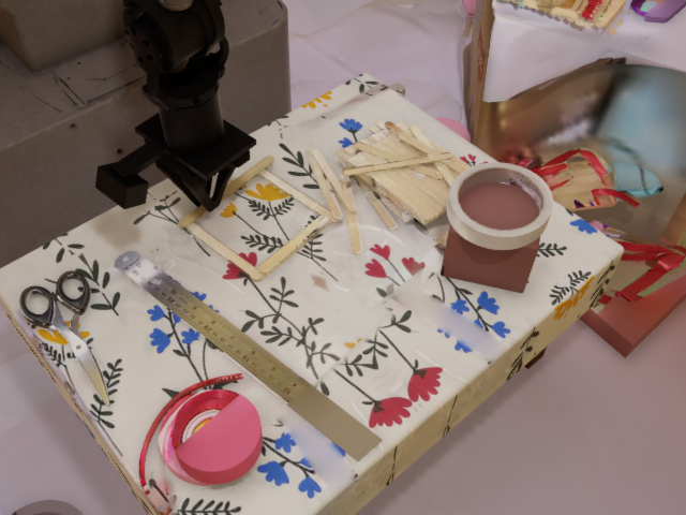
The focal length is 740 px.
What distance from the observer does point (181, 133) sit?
675 millimetres

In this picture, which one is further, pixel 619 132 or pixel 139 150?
pixel 619 132

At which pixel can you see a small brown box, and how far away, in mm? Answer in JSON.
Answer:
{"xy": [516, 262], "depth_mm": 702}

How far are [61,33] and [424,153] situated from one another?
1.513ft

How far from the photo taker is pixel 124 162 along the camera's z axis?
0.665 m

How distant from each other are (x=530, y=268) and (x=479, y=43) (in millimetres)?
562

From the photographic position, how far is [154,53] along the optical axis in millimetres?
597

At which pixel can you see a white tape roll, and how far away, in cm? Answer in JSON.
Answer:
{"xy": [528, 178], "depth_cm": 71.5}

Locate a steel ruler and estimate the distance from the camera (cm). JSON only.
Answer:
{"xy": [317, 406], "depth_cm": 64.8}

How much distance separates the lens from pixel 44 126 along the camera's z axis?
0.828 m

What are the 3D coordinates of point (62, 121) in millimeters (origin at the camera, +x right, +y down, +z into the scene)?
(-318, -154, 836)

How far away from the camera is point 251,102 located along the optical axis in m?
1.017

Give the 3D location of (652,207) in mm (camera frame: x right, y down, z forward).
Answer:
(422, -68, 1025)

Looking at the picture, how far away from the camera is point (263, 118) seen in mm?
1053

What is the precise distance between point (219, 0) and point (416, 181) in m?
0.290

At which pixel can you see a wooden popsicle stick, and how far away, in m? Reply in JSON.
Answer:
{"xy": [240, 181], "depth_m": 0.811}

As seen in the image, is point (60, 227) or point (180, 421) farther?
point (60, 227)

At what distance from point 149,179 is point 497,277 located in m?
0.495

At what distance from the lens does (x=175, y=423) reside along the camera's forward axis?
1.957ft

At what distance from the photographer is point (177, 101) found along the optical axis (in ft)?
2.107

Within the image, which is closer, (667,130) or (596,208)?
(667,130)

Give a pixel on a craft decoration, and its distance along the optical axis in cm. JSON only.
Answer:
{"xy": [588, 182], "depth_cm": 100.7}

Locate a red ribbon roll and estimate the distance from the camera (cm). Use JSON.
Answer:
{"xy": [208, 420], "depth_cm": 59.9}
